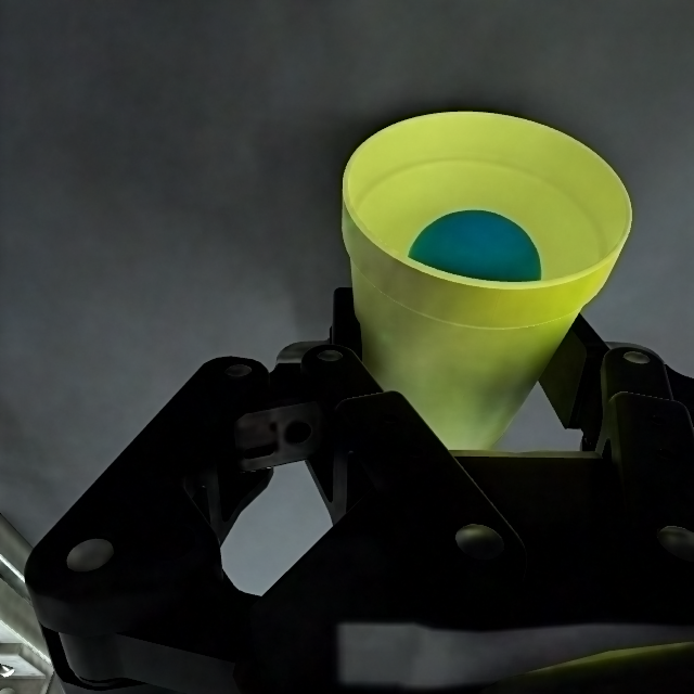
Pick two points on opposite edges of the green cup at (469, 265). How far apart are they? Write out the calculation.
Real span ≈ 5.7 cm
Endpoints: (342, 181), (568, 331)
Apparent span = √((568 - 342)² + (331 - 181)²) = 271 px
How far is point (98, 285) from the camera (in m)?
0.192
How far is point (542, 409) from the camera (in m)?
0.229
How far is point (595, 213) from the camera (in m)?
0.134
